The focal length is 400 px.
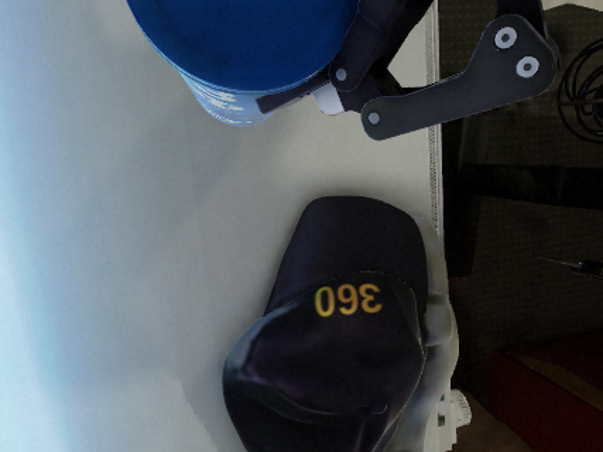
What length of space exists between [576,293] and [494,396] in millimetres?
470

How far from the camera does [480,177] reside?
1.05 m

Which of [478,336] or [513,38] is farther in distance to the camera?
[478,336]

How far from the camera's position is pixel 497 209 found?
1303 millimetres

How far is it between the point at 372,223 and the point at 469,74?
257 millimetres

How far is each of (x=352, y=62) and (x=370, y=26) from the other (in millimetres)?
13

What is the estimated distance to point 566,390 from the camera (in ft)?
3.54

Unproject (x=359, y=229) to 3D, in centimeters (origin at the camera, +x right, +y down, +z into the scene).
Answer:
(5.4, 0.3, 36.7)

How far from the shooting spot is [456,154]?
114.6cm

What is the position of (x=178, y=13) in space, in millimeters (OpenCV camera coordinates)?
(-38, -66, 124)

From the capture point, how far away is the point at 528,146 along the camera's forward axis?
50.68 inches

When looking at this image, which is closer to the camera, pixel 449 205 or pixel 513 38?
pixel 513 38

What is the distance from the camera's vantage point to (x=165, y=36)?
12.4cm

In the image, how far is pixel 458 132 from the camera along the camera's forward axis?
1.14 meters

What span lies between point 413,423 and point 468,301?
3.359ft

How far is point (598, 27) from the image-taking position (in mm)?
1265

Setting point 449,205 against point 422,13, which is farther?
point 449,205
